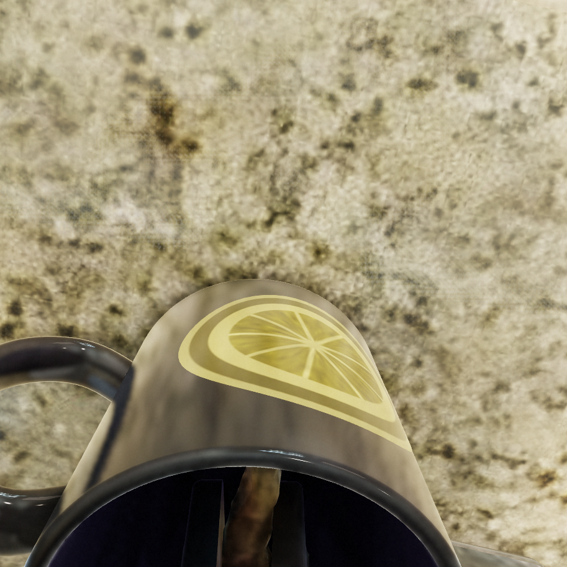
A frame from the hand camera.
Query: What's the depth to the surface at (195, 561)? Give it in meters. Just the number.
Result: 0.106
Query: Estimate how far from the lens the surface at (114, 189) is. Give it in meters. Just the number.
Result: 0.175
Query: I need the depth offset of the surface at (554, 561) relative to the surface at (256, 77), please. Give it in meters. Just the number.
Result: 0.054
Query: Is distance camera to the surface at (512, 228) smaller than 0.11 metres?
Result: Nope.
Query: The surface at (302, 156) — depth? Give it in meters. Just the number.
Result: 0.174
